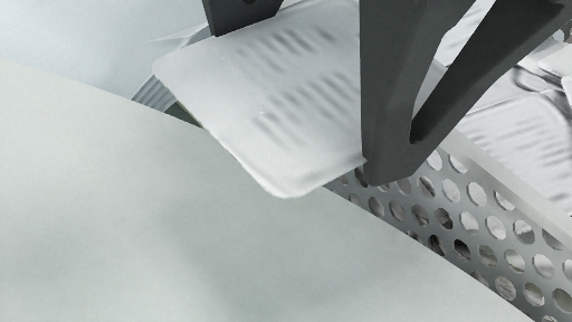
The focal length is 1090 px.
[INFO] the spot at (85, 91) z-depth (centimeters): 39.0
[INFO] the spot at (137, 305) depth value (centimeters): 31.8
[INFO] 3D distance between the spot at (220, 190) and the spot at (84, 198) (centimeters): 4.5
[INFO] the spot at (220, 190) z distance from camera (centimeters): 36.1
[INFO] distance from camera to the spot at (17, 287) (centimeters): 31.6
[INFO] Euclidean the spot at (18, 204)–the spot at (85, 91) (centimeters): 6.2
